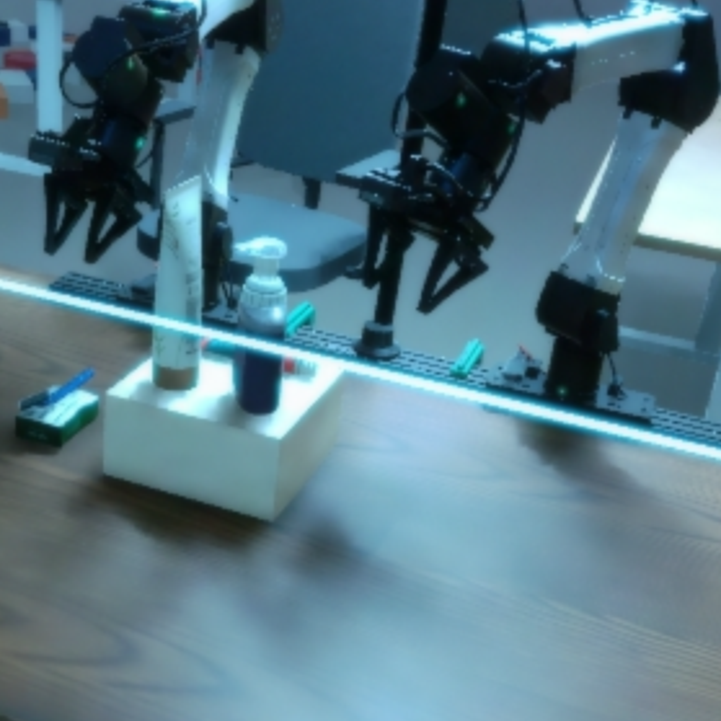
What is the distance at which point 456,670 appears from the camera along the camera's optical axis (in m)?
1.03

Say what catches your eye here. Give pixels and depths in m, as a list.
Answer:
- white cream tube [179,295]: 1.192 m

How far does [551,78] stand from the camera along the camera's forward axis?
1.20 meters

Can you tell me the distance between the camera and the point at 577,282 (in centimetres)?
142.6

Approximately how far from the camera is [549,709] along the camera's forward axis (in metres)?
0.99

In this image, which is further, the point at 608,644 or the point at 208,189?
the point at 208,189

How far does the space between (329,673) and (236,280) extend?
1.79m

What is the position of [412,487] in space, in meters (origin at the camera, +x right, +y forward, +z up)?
(0.055, 1.305, -0.134)

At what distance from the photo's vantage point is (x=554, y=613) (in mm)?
1121

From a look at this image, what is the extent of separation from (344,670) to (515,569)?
242 millimetres

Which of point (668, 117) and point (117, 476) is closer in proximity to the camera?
point (117, 476)

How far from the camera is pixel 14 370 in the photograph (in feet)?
4.75

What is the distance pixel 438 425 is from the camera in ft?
4.75

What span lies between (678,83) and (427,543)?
0.57m

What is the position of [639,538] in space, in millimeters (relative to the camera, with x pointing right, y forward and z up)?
(285, 1262, -182)

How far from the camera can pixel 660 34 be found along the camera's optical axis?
1322mm

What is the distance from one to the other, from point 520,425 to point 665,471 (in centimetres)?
17.6

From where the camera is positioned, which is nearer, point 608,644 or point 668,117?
point 608,644
